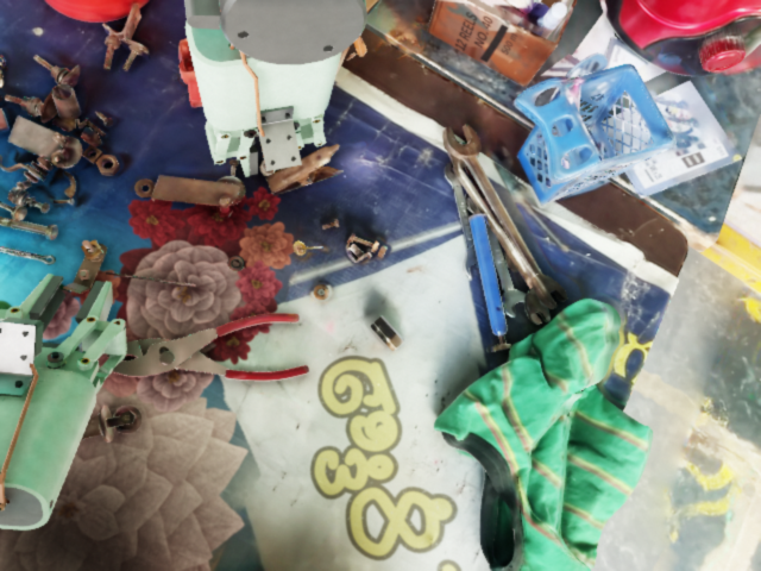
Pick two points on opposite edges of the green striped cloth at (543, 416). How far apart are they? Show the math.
Actual size ≈ 19.8 cm
Opposite edges: (515, 342), (596, 551)
Apparent size = √((596 − 515)² + (551 − 342)²) = 224 px
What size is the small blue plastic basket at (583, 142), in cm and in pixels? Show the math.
Actual size ≈ 13.6 cm
Opposite edges: (517, 158), (649, 92)
Apparent size = √((649 − 517)² + (158 − 92)²) = 148 px
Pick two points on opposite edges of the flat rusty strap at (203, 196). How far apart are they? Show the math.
Actual size ≈ 9.3 cm
Opposite edges: (139, 195), (243, 197)
Apparent size = √((243 − 139)² + (197 − 195)²) = 104 px
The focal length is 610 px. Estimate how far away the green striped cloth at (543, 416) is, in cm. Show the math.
Depth = focal length × actual size ÷ apparent size = 610 × 19.8 ÷ 224 = 53.9 cm
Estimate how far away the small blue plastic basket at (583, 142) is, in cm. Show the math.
Depth = focal length × actual size ÷ apparent size = 610 × 13.6 ÷ 148 = 56.1 cm
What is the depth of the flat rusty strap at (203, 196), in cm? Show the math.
Depth = focal length × actual size ÷ apparent size = 610 × 9.3 ÷ 104 = 54.5 cm
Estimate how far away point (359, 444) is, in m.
0.538
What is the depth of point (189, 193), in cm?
54.8
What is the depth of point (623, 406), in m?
0.594
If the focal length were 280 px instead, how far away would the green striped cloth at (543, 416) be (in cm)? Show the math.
Depth = focal length × actual size ÷ apparent size = 280 × 19.8 ÷ 224 = 24.8 cm
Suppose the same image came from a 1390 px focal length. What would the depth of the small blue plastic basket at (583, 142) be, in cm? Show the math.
Depth = focal length × actual size ÷ apparent size = 1390 × 13.6 ÷ 148 = 127.7 cm
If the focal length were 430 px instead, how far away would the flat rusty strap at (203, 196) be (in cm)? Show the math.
Depth = focal length × actual size ÷ apparent size = 430 × 9.3 ÷ 104 = 38.5 cm
